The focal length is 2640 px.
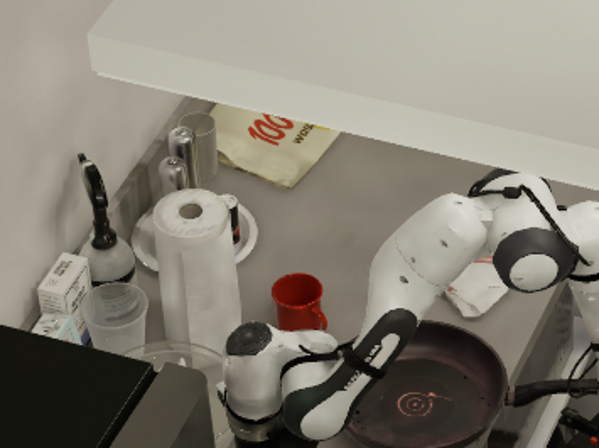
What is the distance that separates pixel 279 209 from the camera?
4898 mm

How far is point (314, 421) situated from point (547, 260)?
42.1 cm

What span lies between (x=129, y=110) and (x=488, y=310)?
74.7cm

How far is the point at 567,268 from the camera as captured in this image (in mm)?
3712

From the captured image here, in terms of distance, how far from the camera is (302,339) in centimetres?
387.8

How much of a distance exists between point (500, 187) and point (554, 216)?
0.305 ft

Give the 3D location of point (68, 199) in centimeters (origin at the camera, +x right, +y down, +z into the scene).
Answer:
(-40.3, -4.3, 462.4)

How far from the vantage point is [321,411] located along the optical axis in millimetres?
3799

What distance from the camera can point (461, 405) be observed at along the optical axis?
176.40 inches

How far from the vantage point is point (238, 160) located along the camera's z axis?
499.1cm

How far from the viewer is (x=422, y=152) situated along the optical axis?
5.00m

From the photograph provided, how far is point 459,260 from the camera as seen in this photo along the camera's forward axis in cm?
373.6

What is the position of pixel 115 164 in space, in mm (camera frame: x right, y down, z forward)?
(-332, -108, 4780)

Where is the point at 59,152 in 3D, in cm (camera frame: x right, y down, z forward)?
(-41.1, -12.3, 454.8)

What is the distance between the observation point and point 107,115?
4.70 metres

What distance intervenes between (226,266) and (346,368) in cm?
74.7
